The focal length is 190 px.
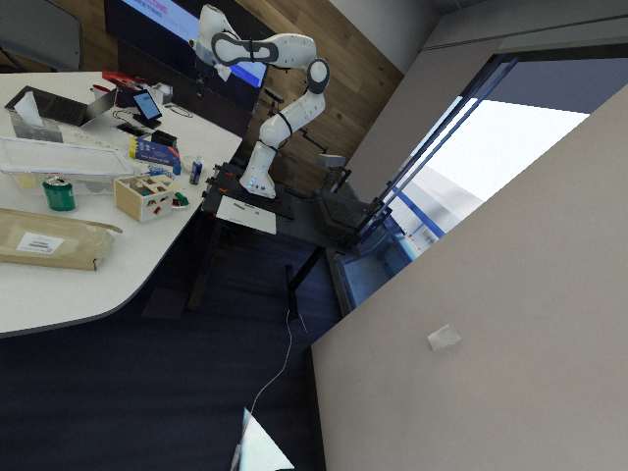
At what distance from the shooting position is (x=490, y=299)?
0.67 m

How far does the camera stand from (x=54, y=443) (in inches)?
30.86

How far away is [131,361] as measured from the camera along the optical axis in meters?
1.06

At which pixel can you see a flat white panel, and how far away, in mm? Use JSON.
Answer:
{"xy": [235, 213], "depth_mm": 972}

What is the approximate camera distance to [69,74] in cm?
140.8

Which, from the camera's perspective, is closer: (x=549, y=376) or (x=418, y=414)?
(x=549, y=376)

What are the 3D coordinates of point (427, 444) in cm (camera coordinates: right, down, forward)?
(41.4, 76.5, 70.1)

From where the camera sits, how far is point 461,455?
617mm

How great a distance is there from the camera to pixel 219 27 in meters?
0.78

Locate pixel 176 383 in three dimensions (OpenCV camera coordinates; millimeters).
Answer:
(-777, 833, 1082)

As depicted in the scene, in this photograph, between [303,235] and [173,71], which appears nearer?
[303,235]

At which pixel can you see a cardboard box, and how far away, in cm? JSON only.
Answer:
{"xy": [26, 245], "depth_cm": 54.9}

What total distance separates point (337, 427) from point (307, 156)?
9.427 feet

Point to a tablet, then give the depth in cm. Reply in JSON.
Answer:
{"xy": [139, 101], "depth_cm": 133.6}

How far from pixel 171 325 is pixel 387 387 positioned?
1335 mm

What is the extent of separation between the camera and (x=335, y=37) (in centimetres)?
208.4

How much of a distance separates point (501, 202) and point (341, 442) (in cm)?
136.8

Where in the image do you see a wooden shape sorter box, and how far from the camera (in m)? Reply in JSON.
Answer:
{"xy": [122, 194], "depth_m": 0.797}

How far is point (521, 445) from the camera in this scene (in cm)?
52.5

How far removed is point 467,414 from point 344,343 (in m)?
0.66

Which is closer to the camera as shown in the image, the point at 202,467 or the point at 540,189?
the point at 540,189
